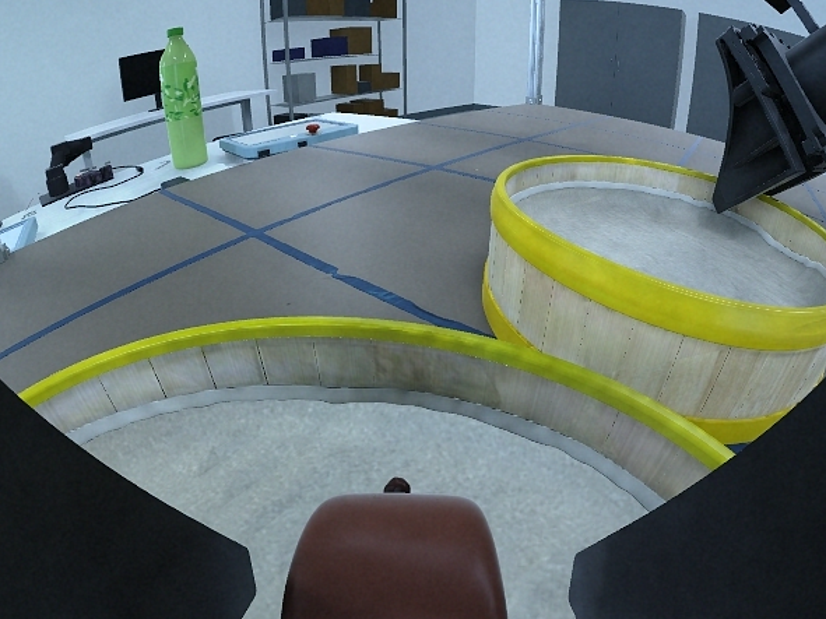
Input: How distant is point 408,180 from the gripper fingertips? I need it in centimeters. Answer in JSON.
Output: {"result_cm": 41.8}
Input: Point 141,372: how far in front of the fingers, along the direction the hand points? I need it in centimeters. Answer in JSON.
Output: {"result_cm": 4.2}
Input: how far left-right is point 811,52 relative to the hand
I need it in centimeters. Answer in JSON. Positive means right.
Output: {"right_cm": 23.0}
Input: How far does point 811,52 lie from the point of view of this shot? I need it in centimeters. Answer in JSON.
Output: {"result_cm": 16.3}
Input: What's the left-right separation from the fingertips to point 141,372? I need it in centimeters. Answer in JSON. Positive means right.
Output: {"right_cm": -8.3}
